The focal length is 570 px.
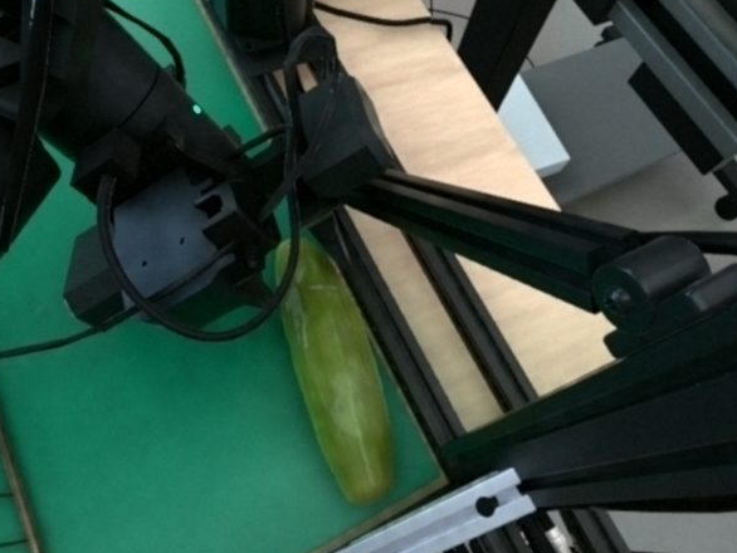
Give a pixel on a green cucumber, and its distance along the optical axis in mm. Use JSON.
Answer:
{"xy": [340, 333], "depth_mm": 325}

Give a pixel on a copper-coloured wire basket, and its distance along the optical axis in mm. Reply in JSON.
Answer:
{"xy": [33, 539], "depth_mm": 304}

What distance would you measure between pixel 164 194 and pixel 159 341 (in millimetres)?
143

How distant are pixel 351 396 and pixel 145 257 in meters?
0.133

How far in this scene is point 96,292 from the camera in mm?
294

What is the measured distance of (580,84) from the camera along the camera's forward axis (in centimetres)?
136.2

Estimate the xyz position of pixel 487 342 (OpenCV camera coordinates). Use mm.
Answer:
(78, 43, 371)

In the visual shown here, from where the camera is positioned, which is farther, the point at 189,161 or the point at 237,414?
the point at 237,414

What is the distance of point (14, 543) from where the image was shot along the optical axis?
0.963 ft

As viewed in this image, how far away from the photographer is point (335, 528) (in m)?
0.329

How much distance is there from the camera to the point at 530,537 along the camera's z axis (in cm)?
36.1

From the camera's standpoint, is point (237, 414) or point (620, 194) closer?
point (237, 414)

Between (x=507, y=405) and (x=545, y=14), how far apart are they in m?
0.517

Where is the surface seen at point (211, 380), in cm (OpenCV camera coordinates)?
(-9.5, 6.3, 35.2)

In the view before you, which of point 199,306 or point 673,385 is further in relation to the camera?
point 199,306

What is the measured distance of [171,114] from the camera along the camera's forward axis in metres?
0.243

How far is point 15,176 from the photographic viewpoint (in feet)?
0.568

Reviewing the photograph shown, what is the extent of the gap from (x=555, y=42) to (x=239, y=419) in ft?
5.164

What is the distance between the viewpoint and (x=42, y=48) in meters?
0.157
